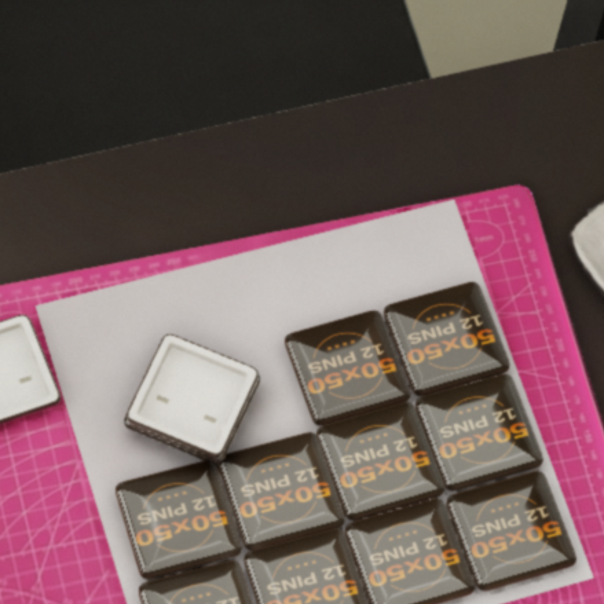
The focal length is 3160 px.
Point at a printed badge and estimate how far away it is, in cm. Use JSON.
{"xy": [434, 563], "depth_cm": 149.7}
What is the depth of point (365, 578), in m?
1.49
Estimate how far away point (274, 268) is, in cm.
156.5
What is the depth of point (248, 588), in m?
1.50
